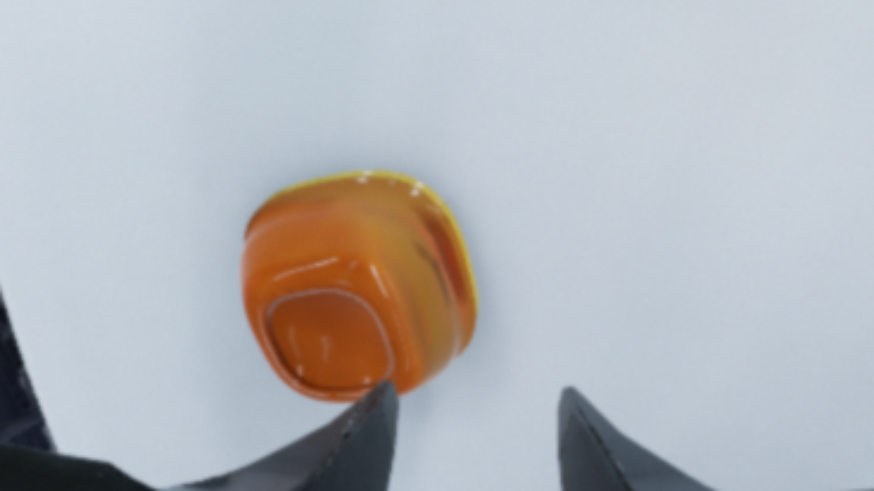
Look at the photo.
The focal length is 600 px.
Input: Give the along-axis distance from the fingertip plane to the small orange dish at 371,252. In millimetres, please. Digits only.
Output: 63
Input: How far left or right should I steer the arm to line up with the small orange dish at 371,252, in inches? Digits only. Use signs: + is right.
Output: -1.5
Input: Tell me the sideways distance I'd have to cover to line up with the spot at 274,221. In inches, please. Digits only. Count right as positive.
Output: -3.2
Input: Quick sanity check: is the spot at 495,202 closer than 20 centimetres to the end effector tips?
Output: Yes
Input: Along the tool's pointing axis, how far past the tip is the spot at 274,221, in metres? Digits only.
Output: 0.081
